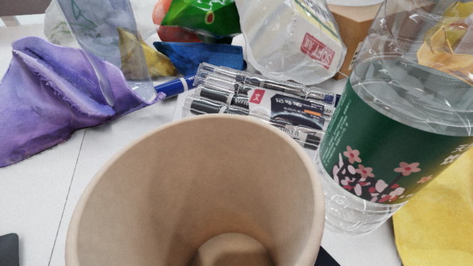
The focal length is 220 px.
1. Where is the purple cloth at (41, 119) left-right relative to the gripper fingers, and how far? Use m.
left: 0.21
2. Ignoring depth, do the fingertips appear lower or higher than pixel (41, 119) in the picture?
lower
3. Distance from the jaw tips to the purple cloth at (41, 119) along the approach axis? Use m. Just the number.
0.15
